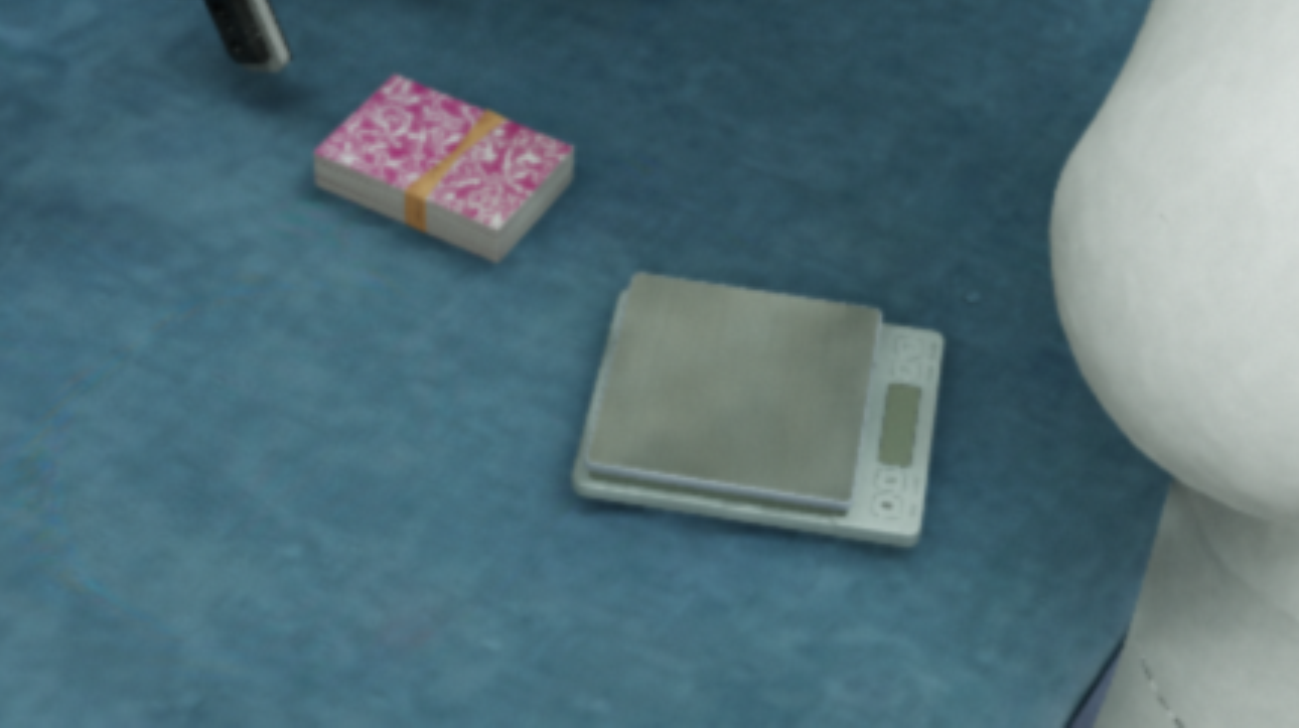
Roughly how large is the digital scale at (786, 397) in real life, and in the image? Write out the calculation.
Actual span ≈ 12.6 cm
Endpoints: (595, 381), (933, 434)
Span in the image = √((933 − 595)² + (434 − 381)²) = 342 px
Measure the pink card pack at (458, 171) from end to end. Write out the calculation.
Actual span ≈ 9.0 cm
Endpoints: (344, 123), (546, 209)
Span in the image = √((546 − 344)² + (209 − 123)²) = 220 px
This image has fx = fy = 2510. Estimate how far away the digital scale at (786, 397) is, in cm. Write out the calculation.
Depth = focal length × actual span / span in the image = 2510 × 12.6 / 342 = 92.5 cm
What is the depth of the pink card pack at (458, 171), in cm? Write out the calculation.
Depth = focal length × actual span / span in the image = 2510 × 9.0 / 220 = 102.7 cm
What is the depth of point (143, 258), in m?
0.980
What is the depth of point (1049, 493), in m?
0.923
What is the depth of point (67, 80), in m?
1.055
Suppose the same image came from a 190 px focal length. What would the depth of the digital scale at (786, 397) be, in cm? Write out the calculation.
Depth = focal length × actual span / span in the image = 190 × 12.6 / 342 = 7.0 cm
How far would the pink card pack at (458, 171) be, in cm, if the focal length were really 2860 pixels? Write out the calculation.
Depth = focal length × actual span / span in the image = 2860 × 9.0 / 220 = 117.0 cm
